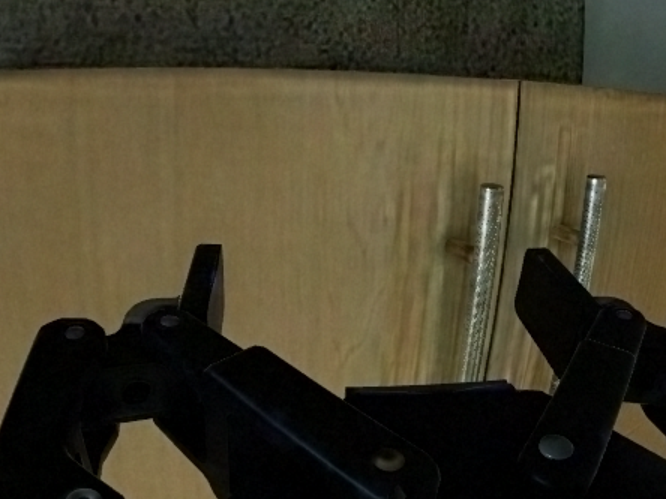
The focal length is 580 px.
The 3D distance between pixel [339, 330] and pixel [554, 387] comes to 15.8 centimeters.
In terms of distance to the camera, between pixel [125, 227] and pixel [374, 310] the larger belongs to pixel [374, 310].
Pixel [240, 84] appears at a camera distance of 23.2 centimeters.
